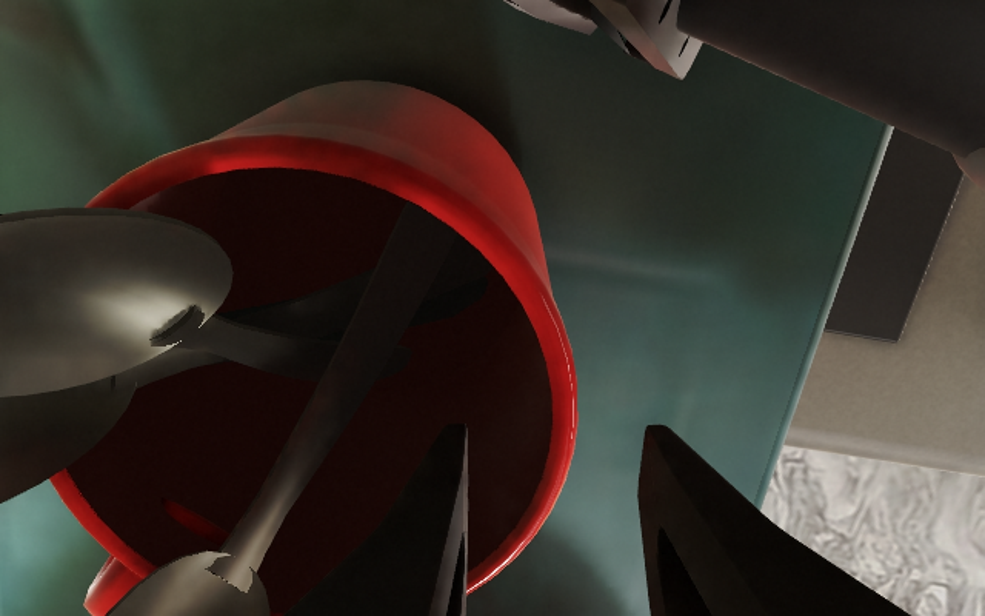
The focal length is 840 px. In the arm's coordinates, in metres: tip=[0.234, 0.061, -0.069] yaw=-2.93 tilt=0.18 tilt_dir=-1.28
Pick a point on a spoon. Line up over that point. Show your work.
Spoon: pixel (163, 294)
Spot straight below the gripper: (552, 434)
Offset right in the image ≈ -0.055 m
Offset up in the image ≈ 0.024 m
Image right, in the arm's axes = (cos(yaw), sin(yaw)) = (cos(-2.93), sin(-2.93)) = (-0.978, -0.210)
Image up, in the arm's axes = (-sin(yaw), cos(yaw)) = (0.210, -0.978)
Move = offset right × image right + offset up × image up = -0.055 × (-0.978, -0.210) + 0.024 × (0.210, -0.978) = (0.059, -0.012) m
New position = tip + move = (0.234, 0.061) + (0.059, -0.012) = (0.293, 0.049) m
Distance to move = √(0.059² + (-0.012)²) = 0.060 m
Lined up already (within 0.02 m)? 0.060 ≥ 0.02, so no
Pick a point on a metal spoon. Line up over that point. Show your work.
Metal spoon: pixel (311, 436)
Spot straight below the gripper: (552, 434)
Offset right in the image ≈ -0.042 m
Offset up in the image ≈ -0.011 m
Image right, in the arm's axes = (cos(yaw), sin(yaw)) = (cos(-2.93), sin(-2.93)) = (-0.978, -0.210)
Image up, in the arm's axes = (-sin(yaw), cos(yaw)) = (0.210, -0.978)
Move = offset right × image right + offset up × image up = -0.042 × (-0.978, -0.210) + (-0.011) × (0.210, -0.978) = (0.039, 0.020) m
New position = tip + move = (0.234, 0.061) + (0.039, 0.020) = (0.273, 0.081) m
Distance to move = √(0.039² + 0.020²) = 0.044 m
Lined up already (within 0.02 m)? 0.044 ≥ 0.02, so no
